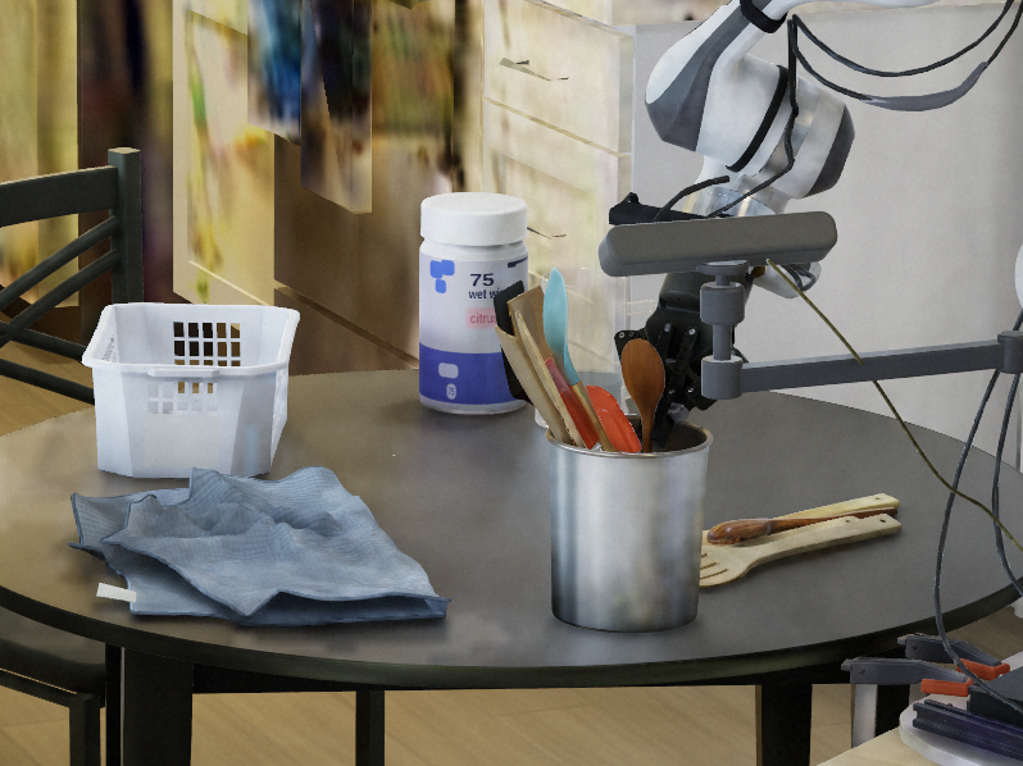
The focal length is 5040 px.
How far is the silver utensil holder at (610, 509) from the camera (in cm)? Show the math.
Physical size ≈ 16.0 cm
Edge pixels: (629, 453), (636, 632)
Size in pixels = √((636 - 629)² + (632 - 453)²) = 179 px
Distance from the camera = focal length · physical size / size in pixels = 5040 · 16.0 / 179 = 450.5 cm
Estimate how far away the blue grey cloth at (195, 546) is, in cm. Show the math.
Physical size ≈ 29.0 cm
Edge pixels: (69, 546), (396, 546)
Size in pixels = 396 - 69 = 327 px
Distance from the camera = focal length · physical size / size in pixels = 5040 · 29.0 / 327 = 447.0 cm
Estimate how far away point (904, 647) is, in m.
4.44
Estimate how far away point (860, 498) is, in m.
4.72
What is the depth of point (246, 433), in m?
4.77
